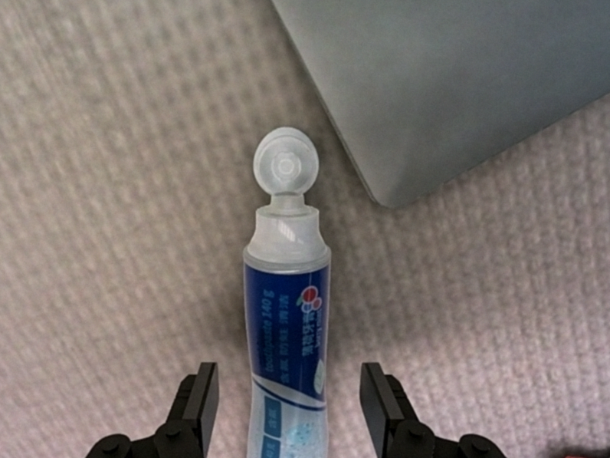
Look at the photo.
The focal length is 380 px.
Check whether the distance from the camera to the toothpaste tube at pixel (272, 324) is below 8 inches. yes
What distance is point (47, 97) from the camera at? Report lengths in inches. Somewhere near 6.4 inches.
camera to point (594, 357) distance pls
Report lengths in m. Estimated at 0.217 metres.
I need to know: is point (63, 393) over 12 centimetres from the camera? yes
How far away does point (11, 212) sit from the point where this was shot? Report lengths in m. Around 0.174 metres.
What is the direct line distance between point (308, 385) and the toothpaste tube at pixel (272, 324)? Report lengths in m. About 0.036 metres.
